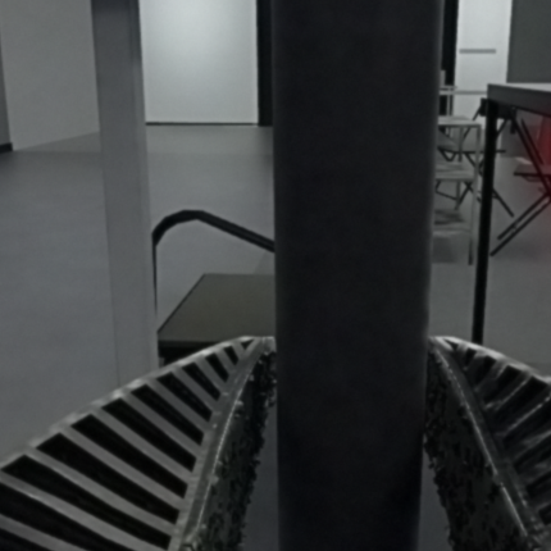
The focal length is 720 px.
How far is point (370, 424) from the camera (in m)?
0.079
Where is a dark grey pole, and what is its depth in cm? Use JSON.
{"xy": [333, 46], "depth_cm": 6.8}
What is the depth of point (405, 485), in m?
0.084
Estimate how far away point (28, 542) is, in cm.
6.2
